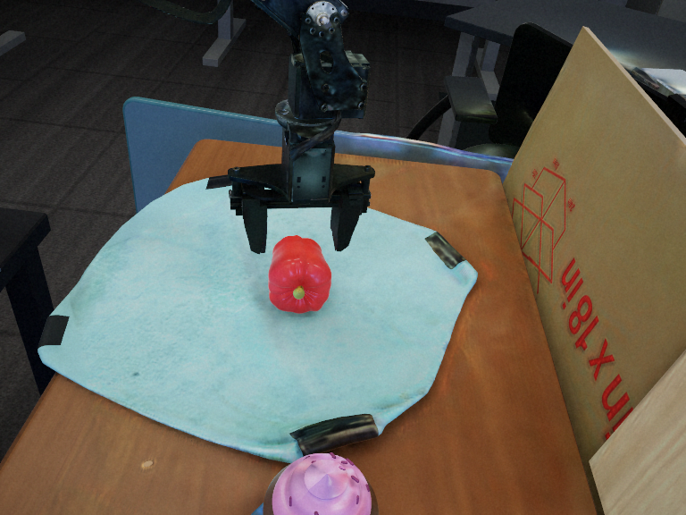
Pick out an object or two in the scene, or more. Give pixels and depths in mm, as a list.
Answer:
- red bell pepper (289, 286): 435 mm

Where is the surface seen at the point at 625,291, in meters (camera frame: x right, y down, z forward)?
(0.184, 0.022, 0.388)

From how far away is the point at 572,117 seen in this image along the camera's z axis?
536mm

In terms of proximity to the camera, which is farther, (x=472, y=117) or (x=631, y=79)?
(x=472, y=117)

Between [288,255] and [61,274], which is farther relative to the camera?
[61,274]

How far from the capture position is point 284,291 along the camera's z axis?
1.434ft

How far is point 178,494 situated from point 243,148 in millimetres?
414

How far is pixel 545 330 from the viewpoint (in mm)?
484

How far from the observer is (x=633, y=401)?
0.352m

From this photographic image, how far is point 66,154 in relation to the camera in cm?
196.9

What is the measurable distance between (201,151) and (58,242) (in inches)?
44.65

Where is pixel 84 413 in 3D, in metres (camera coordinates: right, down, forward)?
(-0.160, 0.097, 0.369)

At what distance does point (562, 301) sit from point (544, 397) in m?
0.088

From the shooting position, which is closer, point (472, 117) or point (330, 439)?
point (330, 439)

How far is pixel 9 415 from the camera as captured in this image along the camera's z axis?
116.3 centimetres

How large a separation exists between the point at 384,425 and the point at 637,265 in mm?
192

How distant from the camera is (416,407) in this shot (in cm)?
39.8

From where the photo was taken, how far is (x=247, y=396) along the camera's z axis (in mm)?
389
